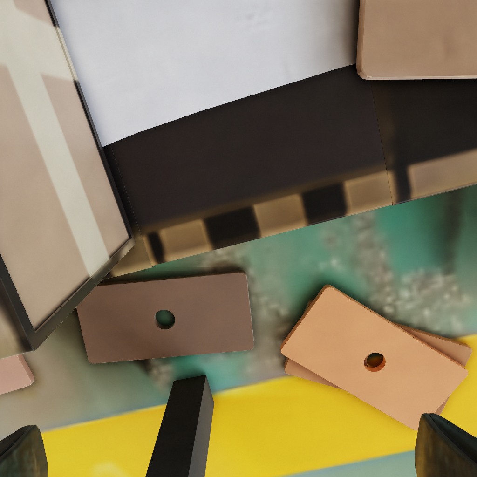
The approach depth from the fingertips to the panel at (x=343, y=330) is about 0.355 m.
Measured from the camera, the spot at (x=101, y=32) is 0.199 m away.
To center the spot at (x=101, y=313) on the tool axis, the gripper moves 0.151 m to the left and 0.183 m down.
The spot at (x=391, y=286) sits 0.445 m from the gripper's fingertips.
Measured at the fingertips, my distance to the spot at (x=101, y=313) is 0.447 m.
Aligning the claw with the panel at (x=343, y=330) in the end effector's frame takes 0.132 m to the right and 0.194 m down.
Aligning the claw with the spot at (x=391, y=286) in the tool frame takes 0.189 m to the right and 0.149 m down.
